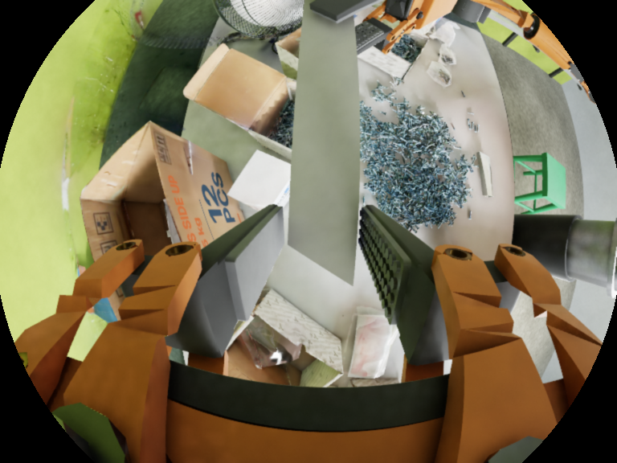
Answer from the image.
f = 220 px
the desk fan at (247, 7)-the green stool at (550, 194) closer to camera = The desk fan.
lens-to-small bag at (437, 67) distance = 14.4 in.
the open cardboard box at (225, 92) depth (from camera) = 11.7 in.
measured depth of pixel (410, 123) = 15.3 in.
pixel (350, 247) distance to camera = 3.7 in.
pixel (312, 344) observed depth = 13.8 in.
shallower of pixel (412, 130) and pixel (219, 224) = Pixel (219, 224).
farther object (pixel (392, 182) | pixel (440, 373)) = Pixel (392, 182).
